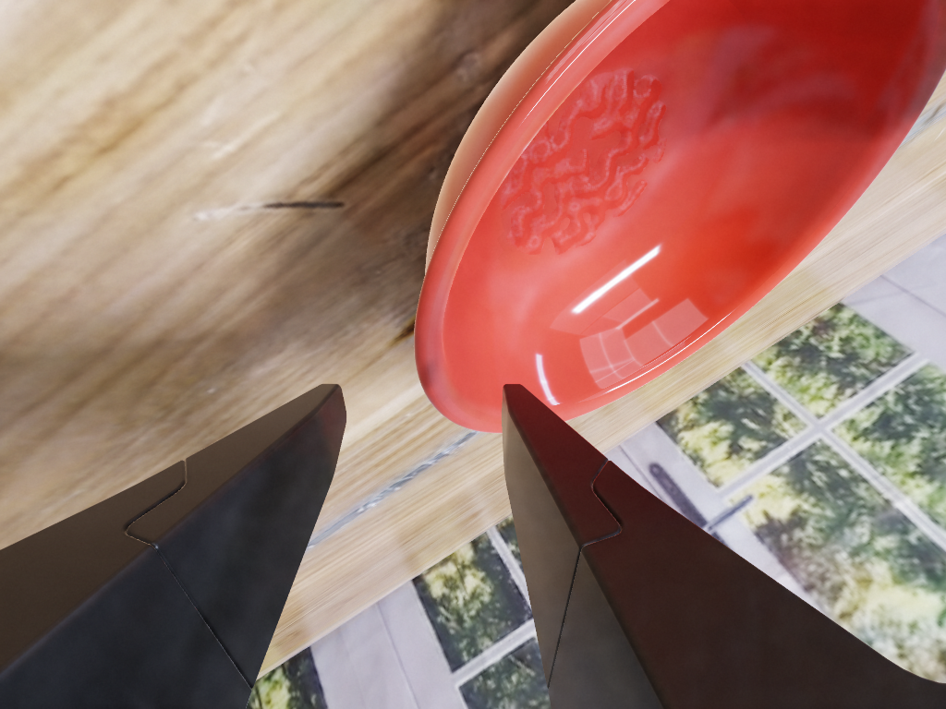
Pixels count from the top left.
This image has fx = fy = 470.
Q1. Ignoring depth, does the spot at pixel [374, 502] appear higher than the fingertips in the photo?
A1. no

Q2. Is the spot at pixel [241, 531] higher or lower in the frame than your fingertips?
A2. lower

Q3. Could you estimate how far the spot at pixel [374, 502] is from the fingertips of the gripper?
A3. approx. 0.235m

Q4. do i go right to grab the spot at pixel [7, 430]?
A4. no

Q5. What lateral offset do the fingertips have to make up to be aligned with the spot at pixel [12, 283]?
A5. 0.098m to the left

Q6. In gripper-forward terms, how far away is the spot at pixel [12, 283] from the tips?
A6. approx. 0.021m

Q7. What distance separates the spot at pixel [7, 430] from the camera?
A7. approx. 0.139m

